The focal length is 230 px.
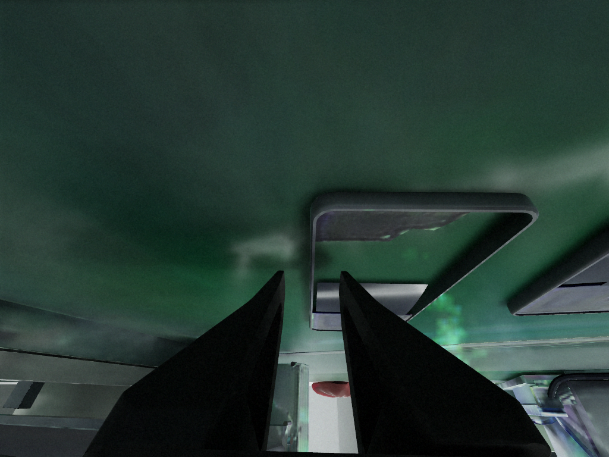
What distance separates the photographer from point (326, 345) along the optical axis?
0.999 ft

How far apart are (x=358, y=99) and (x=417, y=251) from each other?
0.263 feet

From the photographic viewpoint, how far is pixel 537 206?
0.275ft

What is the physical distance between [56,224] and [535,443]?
159 mm

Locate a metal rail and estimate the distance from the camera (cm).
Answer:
(489, 344), 27.2 cm

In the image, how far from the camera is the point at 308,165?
7.2 cm

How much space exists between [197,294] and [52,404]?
2.625ft

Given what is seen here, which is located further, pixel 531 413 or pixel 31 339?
pixel 531 413

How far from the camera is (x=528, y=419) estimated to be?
38mm

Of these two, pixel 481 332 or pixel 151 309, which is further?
pixel 481 332

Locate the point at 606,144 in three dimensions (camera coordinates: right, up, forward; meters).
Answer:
(0.082, 0.023, 0.063)

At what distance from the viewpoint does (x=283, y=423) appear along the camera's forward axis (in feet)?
0.95

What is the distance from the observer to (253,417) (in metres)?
0.08

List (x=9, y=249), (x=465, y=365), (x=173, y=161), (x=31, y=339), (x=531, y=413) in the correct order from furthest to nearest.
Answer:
(x=531, y=413)
(x=31, y=339)
(x=9, y=249)
(x=173, y=161)
(x=465, y=365)

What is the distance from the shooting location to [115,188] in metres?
0.08

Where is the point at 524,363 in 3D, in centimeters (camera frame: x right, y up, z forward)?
(37.0, -22.7, 39.0)

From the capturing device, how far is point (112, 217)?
0.311ft

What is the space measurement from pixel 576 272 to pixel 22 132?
0.703 feet
